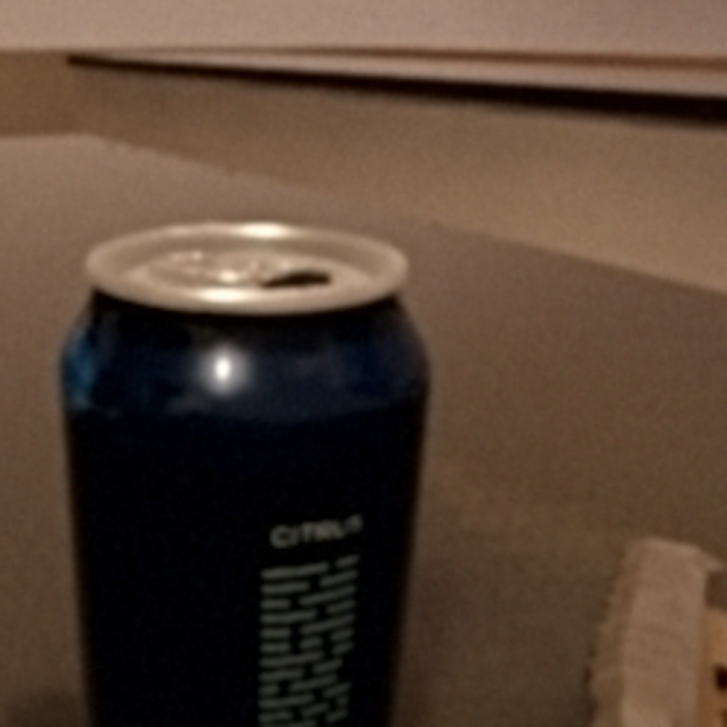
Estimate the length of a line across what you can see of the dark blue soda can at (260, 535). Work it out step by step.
Real size: about 6.0 cm
Edge pixels: (71, 528), (415, 542)
Size in the image = sqrt((415 - 71)^2 + (542 - 528)^2) = 344 px
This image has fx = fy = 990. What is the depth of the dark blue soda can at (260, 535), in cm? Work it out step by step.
Distance = focal length * real size / size in the image = 990 * 6.0 / 344 = 17.3 cm
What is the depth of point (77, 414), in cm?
16.1
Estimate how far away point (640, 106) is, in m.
1.303
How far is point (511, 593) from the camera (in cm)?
30.5
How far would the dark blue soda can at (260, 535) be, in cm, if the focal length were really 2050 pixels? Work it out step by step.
Distance = focal length * real size / size in the image = 2050 * 6.0 / 344 = 35.8 cm
